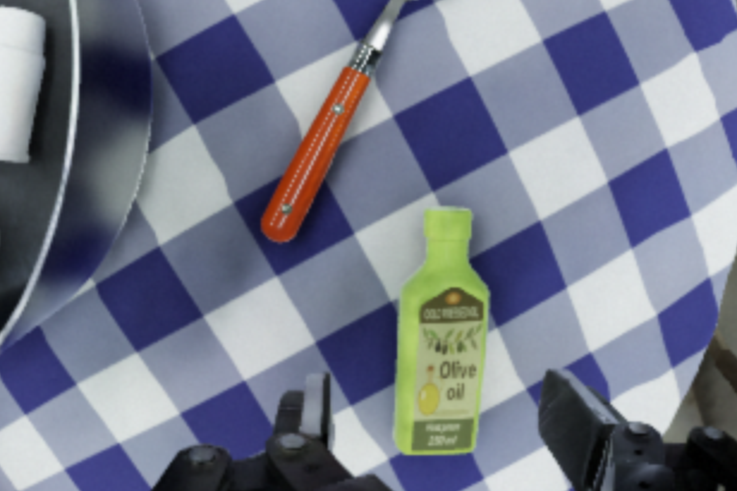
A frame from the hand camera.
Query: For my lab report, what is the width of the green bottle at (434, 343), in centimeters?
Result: 4.2 centimeters
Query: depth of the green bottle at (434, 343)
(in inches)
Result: 9.9 inches
